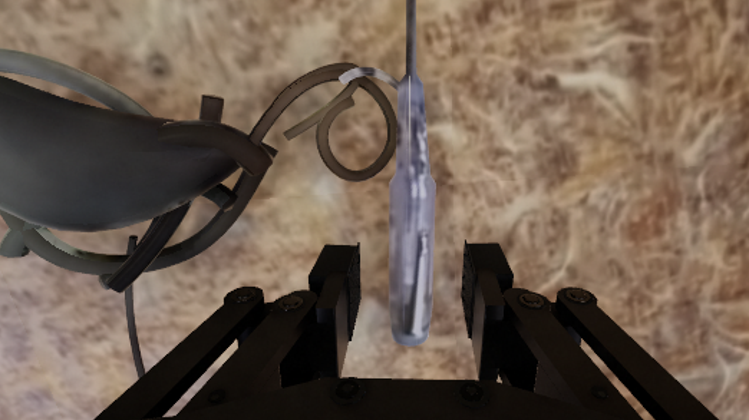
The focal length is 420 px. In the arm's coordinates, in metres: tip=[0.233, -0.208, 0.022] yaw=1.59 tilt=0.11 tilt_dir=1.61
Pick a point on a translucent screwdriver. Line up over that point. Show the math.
Translucent screwdriver: pixel (412, 318)
Going straight down, the gripper lands at: (407, 245)
Error right in the picture ~ 0.002 m
Error up in the picture ~ -0.025 m
Picture right, in the arm's axes = (cos(yaw), sin(yaw)) = (cos(1.59), sin(1.59)) = (-0.019, 1.000)
Picture up, in the arm's axes = (-sin(yaw), cos(yaw)) = (-1.000, -0.019)
Move = error right * picture right + error up * picture up = 0.002 * (-0.019, 1.000) + (-0.025) * (-1.000, -0.019) = (0.025, 0.002) m
Goal = tip + move = (0.233, -0.208) + (0.025, 0.002) = (0.258, -0.206) m
Distance to move = sqrt(0.025**2 + 0.002**2) = 0.025 m
Already lined up (within 0.02 m)? 0.025 >= 0.02, so no
